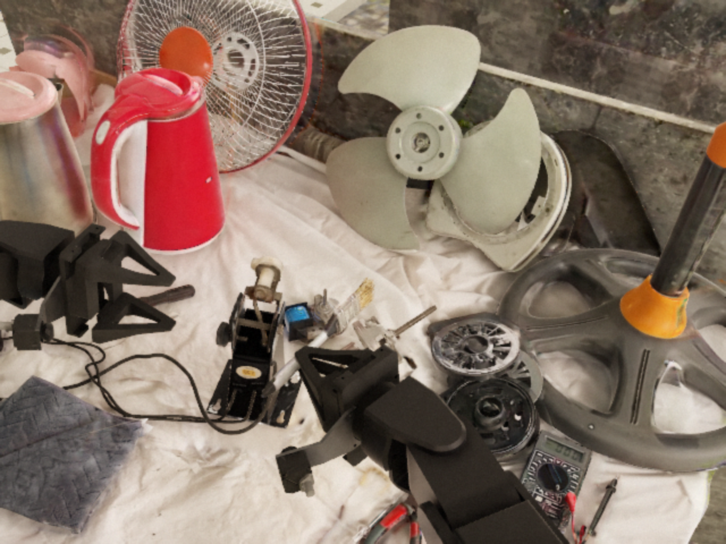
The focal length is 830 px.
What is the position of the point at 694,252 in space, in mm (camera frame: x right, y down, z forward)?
(420, -25, 1046)

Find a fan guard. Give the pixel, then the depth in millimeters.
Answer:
(193, 47), 1317 millimeters

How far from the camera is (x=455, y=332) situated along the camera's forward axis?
1.192 metres

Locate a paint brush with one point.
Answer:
[335, 325]

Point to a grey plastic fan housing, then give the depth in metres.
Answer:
(500, 253), 1.289 metres

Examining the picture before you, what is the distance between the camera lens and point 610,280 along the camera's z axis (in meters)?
1.247

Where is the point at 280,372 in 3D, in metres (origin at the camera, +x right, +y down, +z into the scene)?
(-0.076, 0.093, 0.762)

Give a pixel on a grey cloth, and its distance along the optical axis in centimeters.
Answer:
[44, 467], 96.4 centimeters

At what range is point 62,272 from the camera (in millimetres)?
792

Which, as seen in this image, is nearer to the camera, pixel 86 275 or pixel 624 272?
pixel 86 275

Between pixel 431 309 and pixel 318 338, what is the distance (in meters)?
0.347

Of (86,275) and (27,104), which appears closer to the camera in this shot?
(86,275)

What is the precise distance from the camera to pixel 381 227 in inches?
52.22

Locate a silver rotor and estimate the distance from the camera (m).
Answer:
(361, 325), 1.091 m

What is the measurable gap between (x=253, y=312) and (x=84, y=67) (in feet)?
2.369

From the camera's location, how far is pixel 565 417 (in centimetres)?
107.9

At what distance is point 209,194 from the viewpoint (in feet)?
4.139

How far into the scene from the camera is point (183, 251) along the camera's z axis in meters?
1.283

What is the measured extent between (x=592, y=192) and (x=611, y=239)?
96mm

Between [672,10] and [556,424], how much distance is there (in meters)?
1.010

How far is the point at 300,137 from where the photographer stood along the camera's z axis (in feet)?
4.806

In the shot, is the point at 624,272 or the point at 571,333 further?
the point at 624,272

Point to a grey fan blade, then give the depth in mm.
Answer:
[399, 70], 1293 mm
